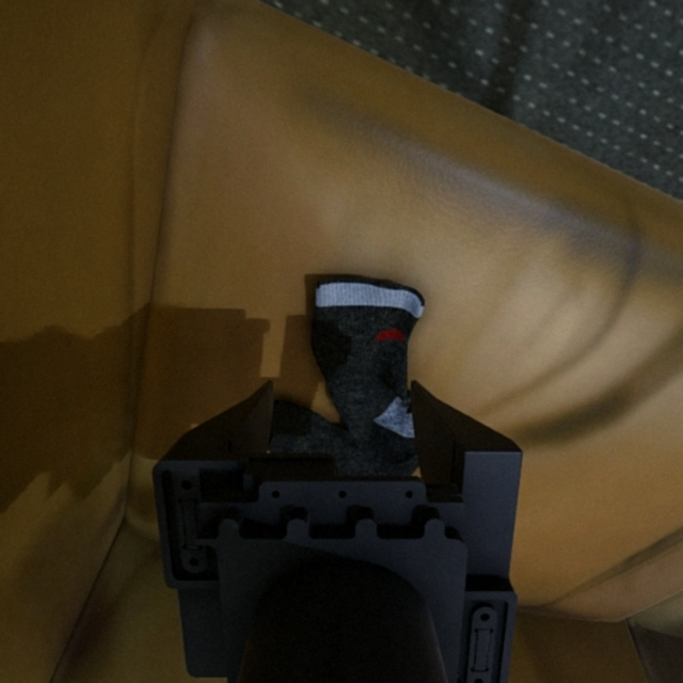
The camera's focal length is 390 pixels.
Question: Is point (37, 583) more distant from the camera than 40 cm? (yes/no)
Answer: no

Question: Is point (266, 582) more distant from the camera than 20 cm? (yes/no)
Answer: no

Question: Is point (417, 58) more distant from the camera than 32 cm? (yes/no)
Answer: yes

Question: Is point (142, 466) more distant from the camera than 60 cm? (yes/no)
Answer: no

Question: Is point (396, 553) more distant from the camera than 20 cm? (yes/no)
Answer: no

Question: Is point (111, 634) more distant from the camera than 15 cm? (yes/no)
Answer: yes

